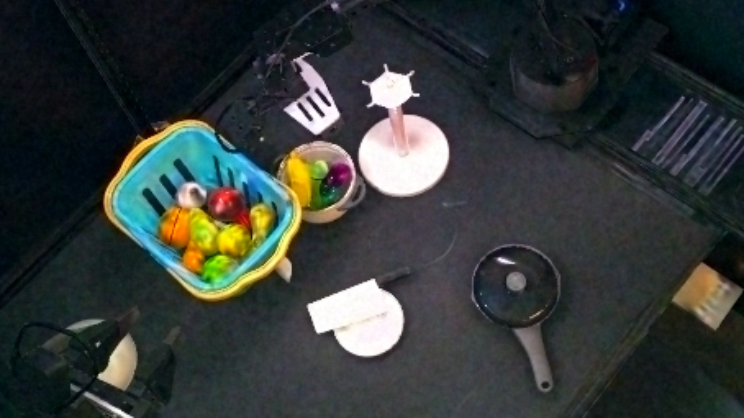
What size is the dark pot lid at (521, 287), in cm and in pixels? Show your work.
Physical size ~ 11.4 cm
Edge pixels: (473, 287), (558, 287)
Size in pixels = 558 - 473 = 85 px
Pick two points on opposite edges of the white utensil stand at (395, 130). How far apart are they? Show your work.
Physical size ~ 11.2 cm
Edge pixels: (368, 130), (440, 130)
Size in pixels = 440 - 368 = 72 px
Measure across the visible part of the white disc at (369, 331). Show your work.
Physical size ~ 9.2 cm
Edge pixels: (349, 350), (399, 306)
Size in pixels = sqrt((399 - 349)**2 + (350 - 306)**2) = 67 px
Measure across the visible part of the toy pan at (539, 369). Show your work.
Physical size ~ 8.1 cm
Edge pixels: (525, 328), (539, 390)
Size in pixels = sqrt((539 - 525)**2 + (390 - 328)**2) = 64 px
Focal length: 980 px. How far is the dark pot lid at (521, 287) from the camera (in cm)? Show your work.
Depth = focal length * physical size / size in pixels = 980 * 11.4 / 85 = 131.4 cm
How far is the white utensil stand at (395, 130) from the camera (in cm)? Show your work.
Depth = focal length * physical size / size in pixels = 980 * 11.2 / 72 = 152.4 cm
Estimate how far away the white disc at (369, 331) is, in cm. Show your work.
Depth = focal length * physical size / size in pixels = 980 * 9.2 / 67 = 134.6 cm
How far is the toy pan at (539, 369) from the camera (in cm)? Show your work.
Depth = focal length * physical size / size in pixels = 980 * 8.1 / 64 = 124.0 cm
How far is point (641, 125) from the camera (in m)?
1.490
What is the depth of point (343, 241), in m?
1.445
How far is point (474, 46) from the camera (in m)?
1.605
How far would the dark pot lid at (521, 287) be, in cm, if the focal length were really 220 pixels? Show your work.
Depth = focal length * physical size / size in pixels = 220 * 11.4 / 85 = 29.5 cm
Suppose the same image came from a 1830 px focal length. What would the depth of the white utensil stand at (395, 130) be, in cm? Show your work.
Depth = focal length * physical size / size in pixels = 1830 * 11.2 / 72 = 284.7 cm
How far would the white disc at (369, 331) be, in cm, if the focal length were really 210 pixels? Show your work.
Depth = focal length * physical size / size in pixels = 210 * 9.2 / 67 = 28.8 cm
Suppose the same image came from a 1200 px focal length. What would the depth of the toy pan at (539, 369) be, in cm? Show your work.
Depth = focal length * physical size / size in pixels = 1200 * 8.1 / 64 = 151.9 cm
